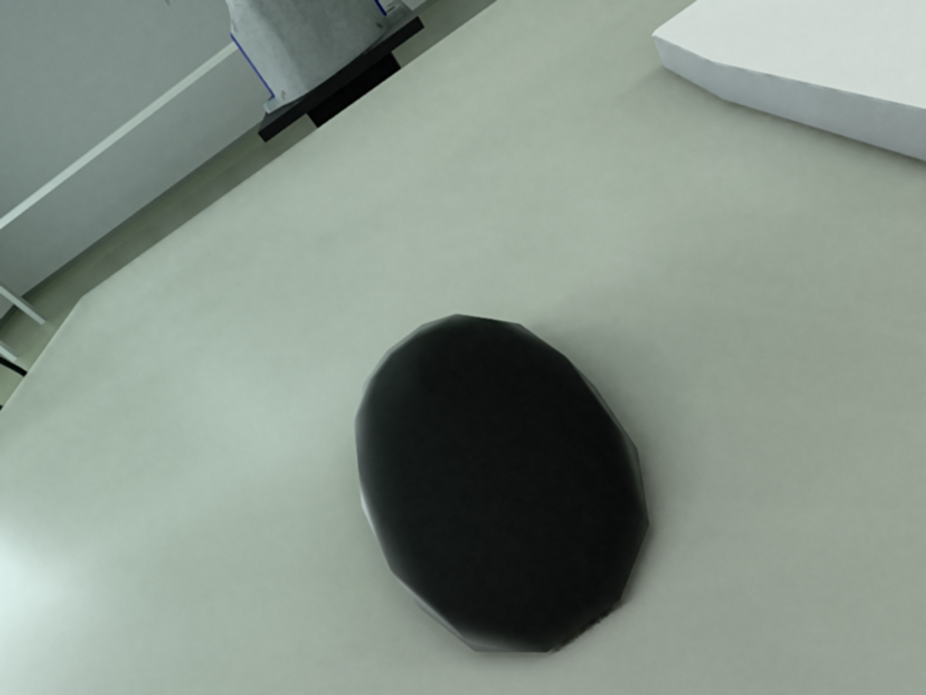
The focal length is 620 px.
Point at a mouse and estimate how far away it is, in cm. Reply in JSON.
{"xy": [486, 464], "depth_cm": 10.8}
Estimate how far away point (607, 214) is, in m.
0.197
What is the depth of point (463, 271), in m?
0.221
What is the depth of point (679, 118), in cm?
21.5
